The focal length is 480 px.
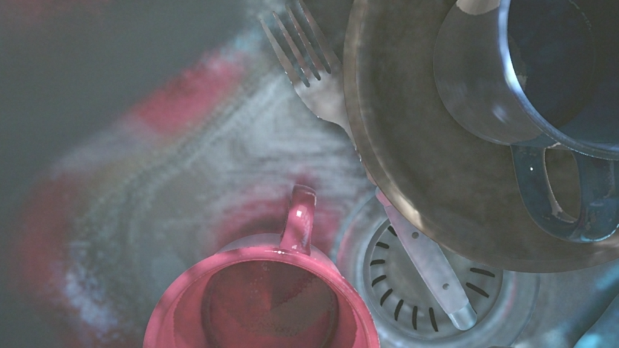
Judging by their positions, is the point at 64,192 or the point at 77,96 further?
the point at 64,192

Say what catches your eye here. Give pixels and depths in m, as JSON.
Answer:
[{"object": "utensil", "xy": [329, 100], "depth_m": 0.251}]

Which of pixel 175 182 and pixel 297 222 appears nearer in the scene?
pixel 297 222

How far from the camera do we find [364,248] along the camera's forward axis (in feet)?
0.876

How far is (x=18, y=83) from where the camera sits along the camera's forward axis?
0.169 meters

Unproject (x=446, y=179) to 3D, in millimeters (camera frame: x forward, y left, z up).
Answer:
(250, -72, -3)

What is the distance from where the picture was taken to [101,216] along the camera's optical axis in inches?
9.99

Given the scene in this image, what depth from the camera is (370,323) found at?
188 millimetres

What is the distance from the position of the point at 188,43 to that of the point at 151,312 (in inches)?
5.70

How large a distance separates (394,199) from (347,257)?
6.6 cm

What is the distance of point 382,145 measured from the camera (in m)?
0.233

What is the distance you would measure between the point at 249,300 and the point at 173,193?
0.070 meters

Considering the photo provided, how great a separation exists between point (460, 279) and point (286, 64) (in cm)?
16.5

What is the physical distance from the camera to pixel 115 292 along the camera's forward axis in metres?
0.257

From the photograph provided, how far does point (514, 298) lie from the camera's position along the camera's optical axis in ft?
0.870

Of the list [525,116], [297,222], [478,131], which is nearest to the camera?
[525,116]

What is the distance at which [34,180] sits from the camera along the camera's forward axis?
0.228 metres

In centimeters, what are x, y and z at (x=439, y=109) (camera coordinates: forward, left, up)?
(24.9, -6.8, 3.4)
